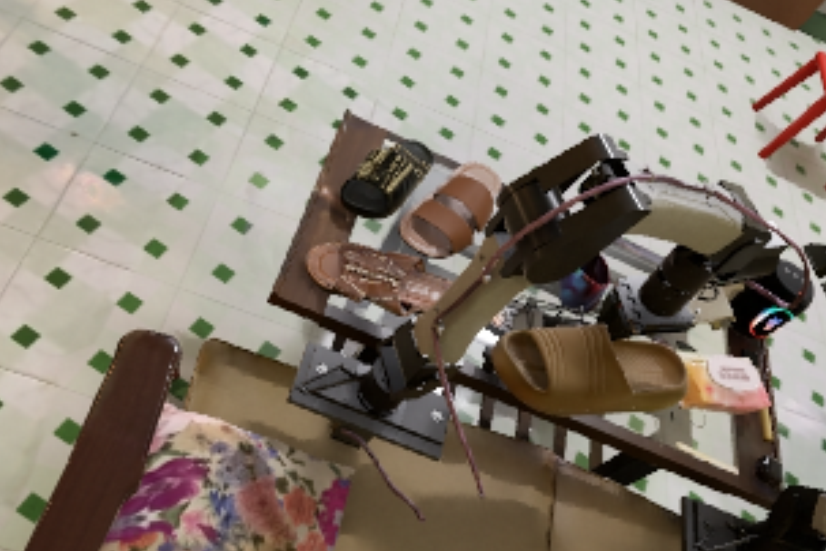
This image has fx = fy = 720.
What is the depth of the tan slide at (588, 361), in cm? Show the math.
True size ≈ 12.0 cm
Edge pixels: (586, 325), (591, 414)
Size in pixels = √((591 − 586)² + (414 − 325)²) = 89 px
Distance from the camera = focal length × true size / size in pixels = 720 × 12.0 / 89 = 97.1 cm
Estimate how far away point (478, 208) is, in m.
1.207
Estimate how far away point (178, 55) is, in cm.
187.0
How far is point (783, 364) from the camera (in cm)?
202.9
